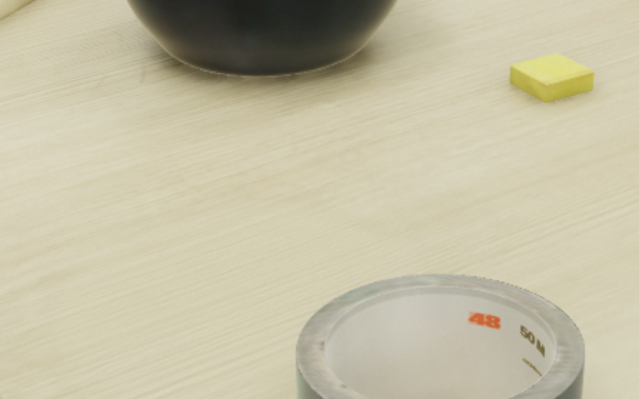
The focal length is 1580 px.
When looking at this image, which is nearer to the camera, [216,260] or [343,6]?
[216,260]

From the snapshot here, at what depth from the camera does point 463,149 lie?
764 mm

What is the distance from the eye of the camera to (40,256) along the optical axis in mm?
676

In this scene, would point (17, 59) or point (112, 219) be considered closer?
point (112, 219)

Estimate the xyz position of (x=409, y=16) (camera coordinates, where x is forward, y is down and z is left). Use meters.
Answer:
(0.925, -0.106, -0.052)

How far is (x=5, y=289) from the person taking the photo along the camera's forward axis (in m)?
0.652

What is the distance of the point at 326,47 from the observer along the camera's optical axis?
2.729 feet

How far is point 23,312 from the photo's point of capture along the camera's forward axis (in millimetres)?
635

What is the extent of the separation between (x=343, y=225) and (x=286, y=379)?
0.124 metres

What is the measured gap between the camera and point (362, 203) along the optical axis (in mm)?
715

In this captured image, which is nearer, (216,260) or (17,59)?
(216,260)

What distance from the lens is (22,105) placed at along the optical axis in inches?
32.29

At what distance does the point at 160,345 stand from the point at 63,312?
4.9cm

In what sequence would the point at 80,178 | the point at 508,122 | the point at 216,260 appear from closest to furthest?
the point at 216,260 → the point at 80,178 → the point at 508,122

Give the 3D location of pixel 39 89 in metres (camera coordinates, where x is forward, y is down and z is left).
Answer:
(0.838, -0.058, 0.148)

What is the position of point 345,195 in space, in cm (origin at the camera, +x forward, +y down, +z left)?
(72.3, -0.2, -1.2)

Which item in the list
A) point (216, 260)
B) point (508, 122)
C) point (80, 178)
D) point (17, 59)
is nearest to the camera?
point (216, 260)

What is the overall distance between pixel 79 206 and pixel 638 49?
1.099 feet

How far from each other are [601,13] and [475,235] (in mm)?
283

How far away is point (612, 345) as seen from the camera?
0.606 meters

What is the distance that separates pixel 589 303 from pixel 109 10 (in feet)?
1.364

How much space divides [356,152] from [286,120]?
0.051 metres

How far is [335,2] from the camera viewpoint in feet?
2.655
